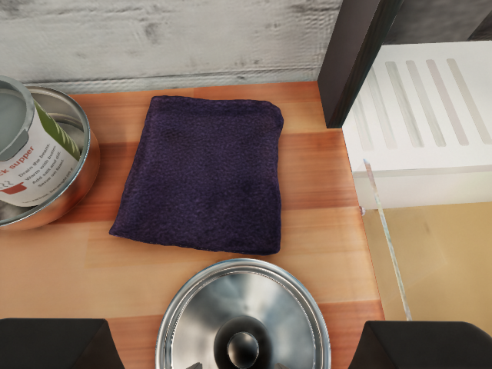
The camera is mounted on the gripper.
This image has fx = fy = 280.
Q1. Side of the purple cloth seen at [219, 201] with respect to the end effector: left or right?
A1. left

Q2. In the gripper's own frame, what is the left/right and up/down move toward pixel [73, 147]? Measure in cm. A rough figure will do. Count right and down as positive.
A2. -11, -10

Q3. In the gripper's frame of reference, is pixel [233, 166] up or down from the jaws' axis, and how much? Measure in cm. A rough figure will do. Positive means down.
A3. -8

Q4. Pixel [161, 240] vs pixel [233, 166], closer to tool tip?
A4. pixel [161, 240]

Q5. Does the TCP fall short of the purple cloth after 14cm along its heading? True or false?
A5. False

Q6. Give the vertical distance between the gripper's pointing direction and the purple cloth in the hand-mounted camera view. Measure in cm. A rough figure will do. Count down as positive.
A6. -7

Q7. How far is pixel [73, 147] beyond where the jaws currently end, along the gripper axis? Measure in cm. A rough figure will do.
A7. 9

